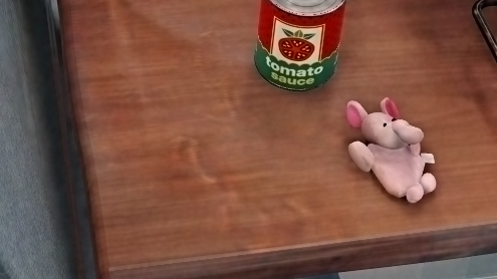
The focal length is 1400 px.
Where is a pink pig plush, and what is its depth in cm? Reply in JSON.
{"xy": [383, 132], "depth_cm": 99.0}
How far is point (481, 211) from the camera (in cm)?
97.6
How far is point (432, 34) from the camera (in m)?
1.10
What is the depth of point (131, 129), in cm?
102.3
